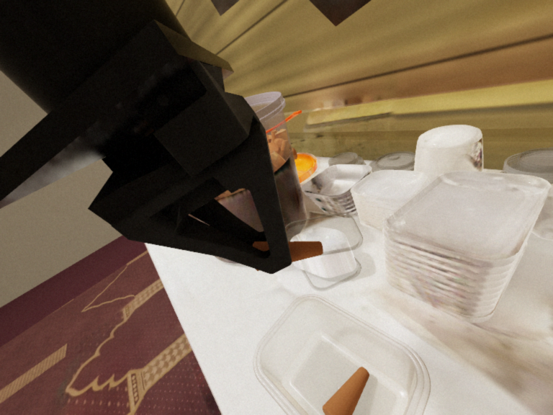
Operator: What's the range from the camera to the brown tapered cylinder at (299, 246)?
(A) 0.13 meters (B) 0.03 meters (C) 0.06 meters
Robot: A
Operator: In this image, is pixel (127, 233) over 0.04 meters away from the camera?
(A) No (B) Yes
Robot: B
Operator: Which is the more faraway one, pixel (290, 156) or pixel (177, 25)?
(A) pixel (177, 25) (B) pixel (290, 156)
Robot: B
